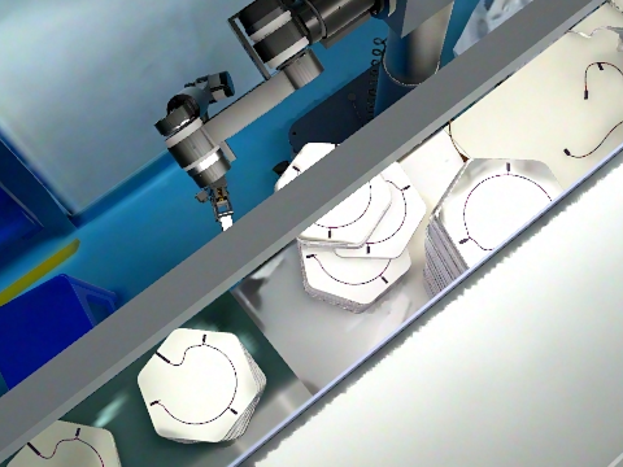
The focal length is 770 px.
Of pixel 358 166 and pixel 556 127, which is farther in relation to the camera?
pixel 556 127

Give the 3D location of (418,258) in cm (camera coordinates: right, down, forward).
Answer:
(25.8, 6.1, 186.3)

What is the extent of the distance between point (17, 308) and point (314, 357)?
3.028 ft

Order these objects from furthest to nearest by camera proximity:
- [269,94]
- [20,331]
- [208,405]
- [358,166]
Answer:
1. [20,331]
2. [208,405]
3. [269,94]
4. [358,166]

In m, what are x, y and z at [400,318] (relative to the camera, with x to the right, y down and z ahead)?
(0.209, 0.200, 1.817)

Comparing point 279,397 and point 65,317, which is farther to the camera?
point 65,317

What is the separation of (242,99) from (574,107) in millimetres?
983

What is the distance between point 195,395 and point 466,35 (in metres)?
1.62

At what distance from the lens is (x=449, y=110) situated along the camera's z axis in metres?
0.97

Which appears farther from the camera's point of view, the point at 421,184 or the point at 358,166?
the point at 421,184

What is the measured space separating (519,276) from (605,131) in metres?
0.82

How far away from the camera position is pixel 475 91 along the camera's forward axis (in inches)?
38.63

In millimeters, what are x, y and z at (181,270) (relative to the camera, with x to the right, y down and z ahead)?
(-153, 43, 907)

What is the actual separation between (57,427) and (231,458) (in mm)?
394

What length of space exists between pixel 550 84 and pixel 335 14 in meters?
0.82

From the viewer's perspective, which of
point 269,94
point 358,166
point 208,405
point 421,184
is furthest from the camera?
point 421,184

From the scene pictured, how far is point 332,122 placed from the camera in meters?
2.56

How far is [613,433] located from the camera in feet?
4.05

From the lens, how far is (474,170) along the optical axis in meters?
1.49

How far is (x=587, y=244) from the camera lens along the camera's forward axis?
4.387 ft

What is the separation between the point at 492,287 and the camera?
1.32m

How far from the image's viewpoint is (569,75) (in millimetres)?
2013

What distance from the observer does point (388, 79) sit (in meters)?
1.97
